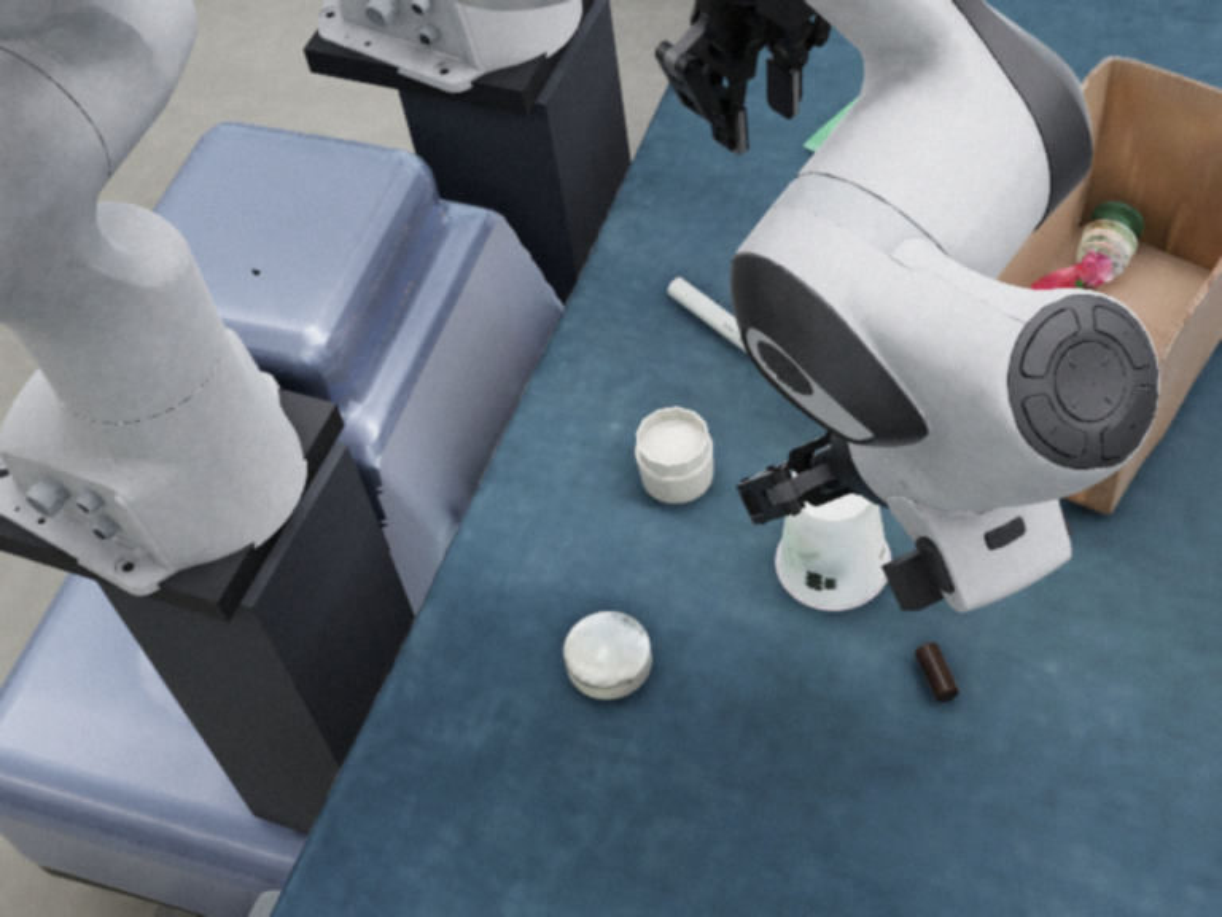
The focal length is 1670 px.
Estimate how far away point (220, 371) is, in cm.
102.9
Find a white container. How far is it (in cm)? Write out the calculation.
Location: (688, 473)
Opposite edges: (673, 407), (673, 502)
Span in the image = 502 - 407 = 95 px
Physical span ≈ 6.3 cm
Distance = focal length · physical span / span in the image = 1670 · 6.3 / 95 = 110.7 cm
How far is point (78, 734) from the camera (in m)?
1.572
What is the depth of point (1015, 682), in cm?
101.6
